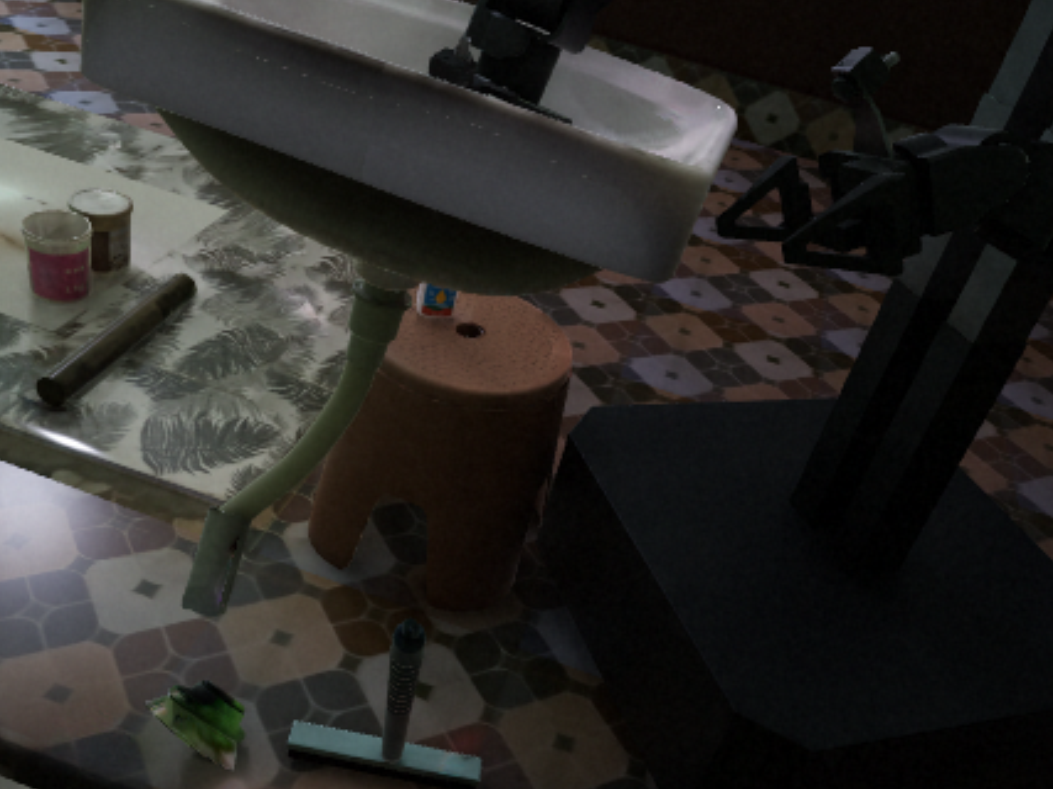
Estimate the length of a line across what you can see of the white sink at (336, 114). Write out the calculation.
Real size ≈ 42.6 cm
Opposite edges: (81, 23), (687, 240)
Apparent size = √((687 - 81)² + (240 - 23)²) = 644 px
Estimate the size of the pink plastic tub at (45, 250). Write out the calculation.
Real size ≈ 16.5 cm
Opposite edges: (55, 209), (55, 302)
Apparent size = 302 - 209 = 93 px
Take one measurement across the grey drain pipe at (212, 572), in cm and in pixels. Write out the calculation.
Real size ≈ 9.3 cm
Opposite edges: (201, 613), (230, 513)
Apparent size = √((230 - 201)² + (613 - 513)²) = 104 px
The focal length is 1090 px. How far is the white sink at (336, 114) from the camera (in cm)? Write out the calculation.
Depth = focal length · real size / apparent size = 1090 · 42.6 / 644 = 72.1 cm
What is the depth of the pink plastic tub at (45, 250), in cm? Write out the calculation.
Depth = focal length · real size / apparent size = 1090 · 16.5 / 93 = 193.4 cm
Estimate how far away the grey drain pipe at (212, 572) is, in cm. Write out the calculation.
Depth = focal length · real size / apparent size = 1090 · 9.3 / 104 = 97.5 cm
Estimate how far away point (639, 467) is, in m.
1.48
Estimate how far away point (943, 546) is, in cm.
146.8
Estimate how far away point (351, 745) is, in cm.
128.4
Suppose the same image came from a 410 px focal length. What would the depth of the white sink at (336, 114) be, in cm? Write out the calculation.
Depth = focal length · real size / apparent size = 410 · 42.6 / 644 = 27.1 cm
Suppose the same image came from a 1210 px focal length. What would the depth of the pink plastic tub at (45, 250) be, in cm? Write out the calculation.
Depth = focal length · real size / apparent size = 1210 · 16.5 / 93 = 214.7 cm
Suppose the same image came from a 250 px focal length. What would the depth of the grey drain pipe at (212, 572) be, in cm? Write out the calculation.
Depth = focal length · real size / apparent size = 250 · 9.3 / 104 = 22.4 cm
